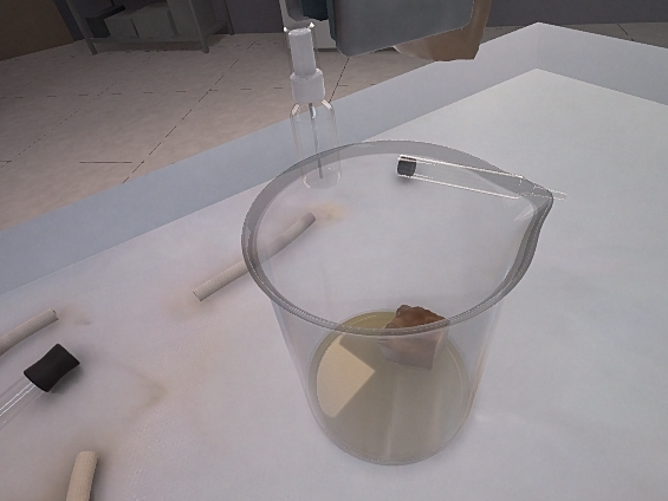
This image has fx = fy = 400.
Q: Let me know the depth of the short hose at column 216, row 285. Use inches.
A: 8.6
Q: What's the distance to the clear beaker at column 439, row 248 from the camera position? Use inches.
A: 6.0
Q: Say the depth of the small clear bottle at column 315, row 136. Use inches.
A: 9.8
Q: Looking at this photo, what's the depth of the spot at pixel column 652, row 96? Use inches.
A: 12.7
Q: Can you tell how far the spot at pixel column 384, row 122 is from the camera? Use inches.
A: 13.5
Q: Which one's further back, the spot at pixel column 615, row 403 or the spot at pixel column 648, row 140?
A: spot at pixel column 648, row 140
